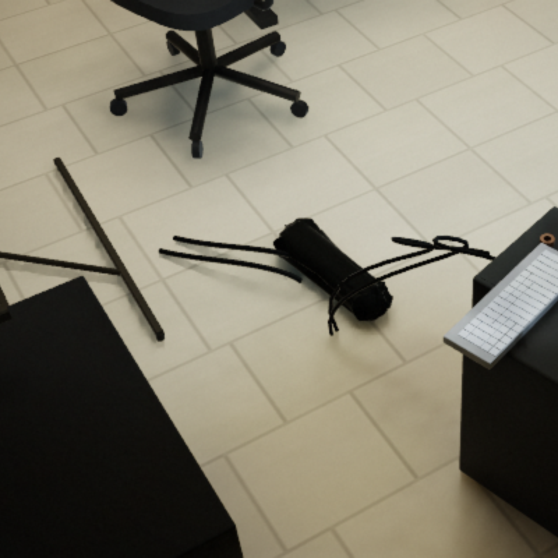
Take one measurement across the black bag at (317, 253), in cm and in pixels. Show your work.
Real size ≈ 12.1 cm
Endpoints: (300, 271), (330, 240)
Size in pixels = √((330 − 300)² + (271 − 240)²) = 43 px
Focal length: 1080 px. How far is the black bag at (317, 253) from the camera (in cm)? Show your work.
Depth = focal length × real size / size in pixels = 1080 × 12.1 / 43 = 303.9 cm
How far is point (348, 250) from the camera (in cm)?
304.4
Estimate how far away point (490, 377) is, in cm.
219.5
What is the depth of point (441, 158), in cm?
332.7
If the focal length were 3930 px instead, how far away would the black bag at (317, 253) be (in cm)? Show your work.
Depth = focal length × real size / size in pixels = 3930 × 12.1 / 43 = 1105.9 cm
